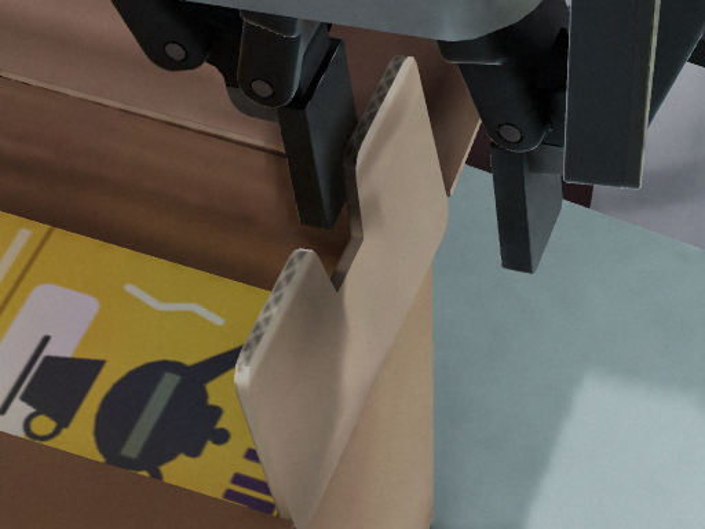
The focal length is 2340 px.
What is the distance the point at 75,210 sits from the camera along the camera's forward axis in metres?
0.603

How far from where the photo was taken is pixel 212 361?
57.2 centimetres

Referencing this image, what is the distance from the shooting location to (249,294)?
1.922ft

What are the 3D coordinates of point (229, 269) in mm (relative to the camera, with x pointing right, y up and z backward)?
(-31, -1, -597)

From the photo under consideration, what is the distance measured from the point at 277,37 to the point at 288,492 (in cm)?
9.6

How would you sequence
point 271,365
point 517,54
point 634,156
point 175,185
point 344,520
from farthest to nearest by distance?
point 175,185 → point 344,520 → point 271,365 → point 517,54 → point 634,156

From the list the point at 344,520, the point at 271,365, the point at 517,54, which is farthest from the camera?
the point at 344,520

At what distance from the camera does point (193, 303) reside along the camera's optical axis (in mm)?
584

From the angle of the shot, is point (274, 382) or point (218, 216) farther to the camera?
point (218, 216)

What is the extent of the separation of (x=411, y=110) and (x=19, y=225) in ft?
0.438

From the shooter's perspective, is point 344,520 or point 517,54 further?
point 344,520

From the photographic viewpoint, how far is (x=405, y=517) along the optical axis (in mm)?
610

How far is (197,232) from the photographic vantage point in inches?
23.24

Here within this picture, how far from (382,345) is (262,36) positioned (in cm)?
9.5

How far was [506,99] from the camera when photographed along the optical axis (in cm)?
44.0

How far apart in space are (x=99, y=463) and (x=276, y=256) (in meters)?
0.106

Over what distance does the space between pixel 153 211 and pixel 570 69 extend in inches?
16.00

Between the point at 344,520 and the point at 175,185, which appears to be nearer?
the point at 344,520

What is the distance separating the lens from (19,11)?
0.580 metres

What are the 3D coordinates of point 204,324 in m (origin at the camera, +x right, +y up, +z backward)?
(-0.037, -0.015, -0.580)

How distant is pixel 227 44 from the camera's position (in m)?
0.467

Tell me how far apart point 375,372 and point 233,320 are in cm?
7.2

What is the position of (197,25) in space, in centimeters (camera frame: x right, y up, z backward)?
(-3.1, 4.7, -46.1)
